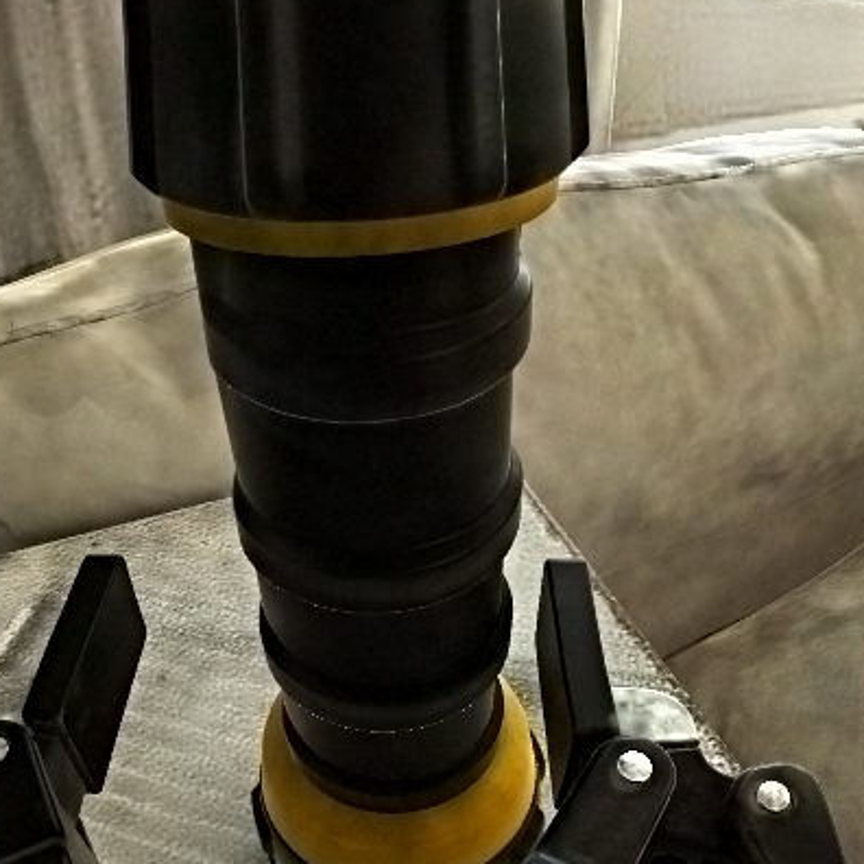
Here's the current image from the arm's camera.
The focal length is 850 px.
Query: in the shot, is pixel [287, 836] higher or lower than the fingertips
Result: Pixel [287, 836] is lower in the shot.
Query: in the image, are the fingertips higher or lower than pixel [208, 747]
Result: The fingertips are higher in the image.
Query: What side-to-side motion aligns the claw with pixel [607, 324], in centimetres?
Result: About 10.5cm to the right, I think.
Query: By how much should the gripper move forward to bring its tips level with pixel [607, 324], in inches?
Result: 9.9in or so.
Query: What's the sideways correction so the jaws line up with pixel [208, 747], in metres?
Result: Just about 0.047m to the left.
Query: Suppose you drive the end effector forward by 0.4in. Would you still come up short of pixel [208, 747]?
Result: yes
